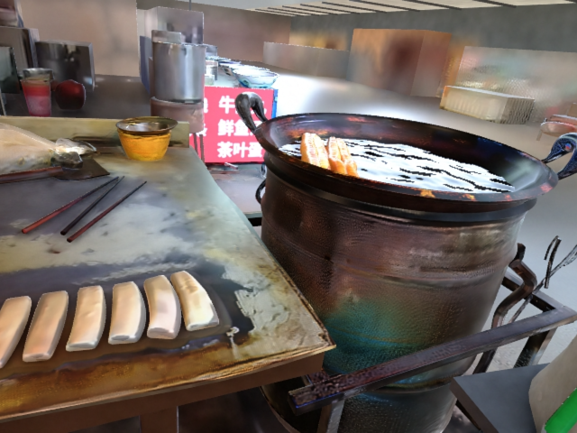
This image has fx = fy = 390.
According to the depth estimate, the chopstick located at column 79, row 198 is 67 cm from the camera.
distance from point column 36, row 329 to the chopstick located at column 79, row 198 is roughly 35 cm
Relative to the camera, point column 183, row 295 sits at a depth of 45 cm.
